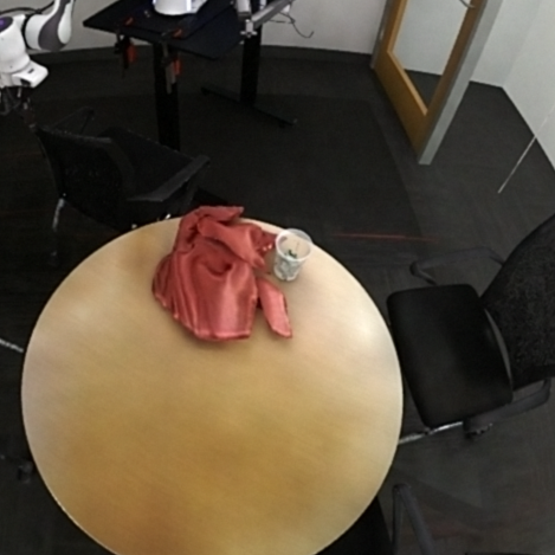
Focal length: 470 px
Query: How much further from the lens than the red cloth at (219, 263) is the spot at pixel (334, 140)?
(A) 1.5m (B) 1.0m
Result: (A)
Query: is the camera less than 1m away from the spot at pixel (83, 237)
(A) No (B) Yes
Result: (A)
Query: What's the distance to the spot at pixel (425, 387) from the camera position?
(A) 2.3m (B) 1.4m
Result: (B)
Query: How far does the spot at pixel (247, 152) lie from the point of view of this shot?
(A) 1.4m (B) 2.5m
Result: (B)
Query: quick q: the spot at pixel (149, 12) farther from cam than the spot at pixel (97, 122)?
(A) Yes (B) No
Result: (B)
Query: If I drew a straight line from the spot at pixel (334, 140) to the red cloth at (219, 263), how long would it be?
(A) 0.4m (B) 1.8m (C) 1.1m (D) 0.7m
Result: (B)
